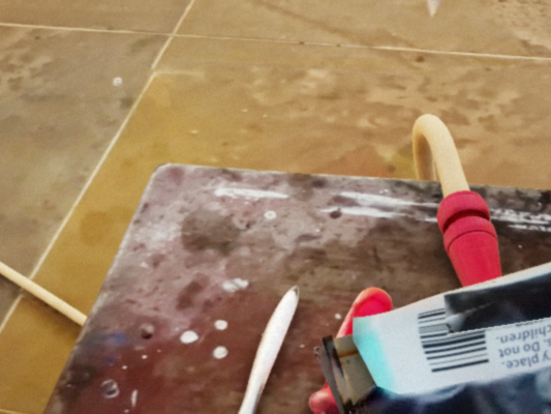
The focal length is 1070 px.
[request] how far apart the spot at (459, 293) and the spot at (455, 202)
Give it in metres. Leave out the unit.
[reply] 0.431
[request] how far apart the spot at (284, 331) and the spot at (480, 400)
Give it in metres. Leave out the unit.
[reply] 0.420
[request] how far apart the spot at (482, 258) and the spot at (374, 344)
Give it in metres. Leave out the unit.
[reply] 0.410
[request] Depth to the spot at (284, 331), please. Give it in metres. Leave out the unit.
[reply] 0.655
